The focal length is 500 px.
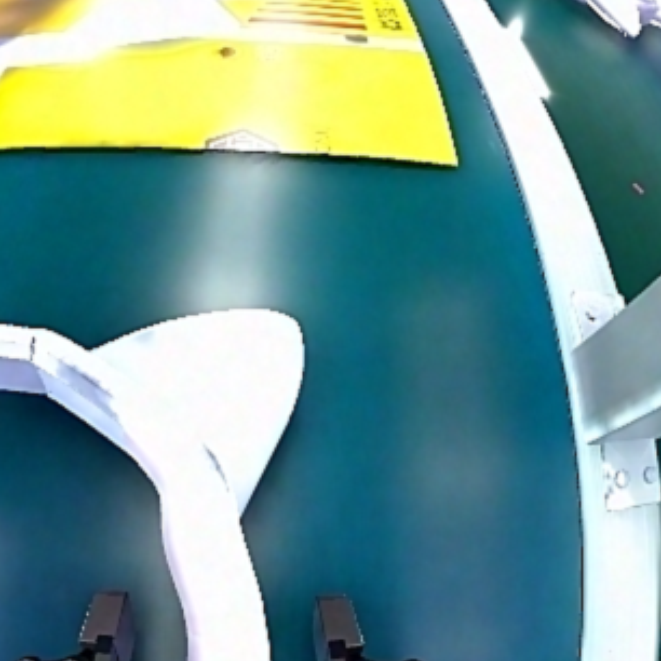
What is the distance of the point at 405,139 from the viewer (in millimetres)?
218

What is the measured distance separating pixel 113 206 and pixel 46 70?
0.370 ft

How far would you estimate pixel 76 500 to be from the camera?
133mm

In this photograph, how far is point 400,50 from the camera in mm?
252

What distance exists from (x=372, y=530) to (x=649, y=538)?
11.3 centimetres

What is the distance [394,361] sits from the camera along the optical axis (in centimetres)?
17.2

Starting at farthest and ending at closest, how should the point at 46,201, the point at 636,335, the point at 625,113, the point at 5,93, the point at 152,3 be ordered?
1. the point at 625,113
2. the point at 152,3
3. the point at 5,93
4. the point at 46,201
5. the point at 636,335

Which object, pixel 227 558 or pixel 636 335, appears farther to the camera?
pixel 636 335

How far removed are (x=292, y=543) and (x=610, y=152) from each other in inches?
10.82

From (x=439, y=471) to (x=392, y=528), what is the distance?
0.024 metres

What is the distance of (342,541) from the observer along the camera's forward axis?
14.3 centimetres

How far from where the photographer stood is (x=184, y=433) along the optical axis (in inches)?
4.45

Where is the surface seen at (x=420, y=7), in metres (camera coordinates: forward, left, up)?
(0.294, -0.072, 0.219)

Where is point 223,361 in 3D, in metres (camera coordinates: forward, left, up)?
(0.129, 0.028, -0.008)

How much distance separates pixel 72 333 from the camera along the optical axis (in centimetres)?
15.5

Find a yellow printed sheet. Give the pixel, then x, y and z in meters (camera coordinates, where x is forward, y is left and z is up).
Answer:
(260, 33), at (0.244, 0.034, 0.167)

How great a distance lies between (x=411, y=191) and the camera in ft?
0.685

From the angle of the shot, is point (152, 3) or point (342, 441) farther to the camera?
point (152, 3)
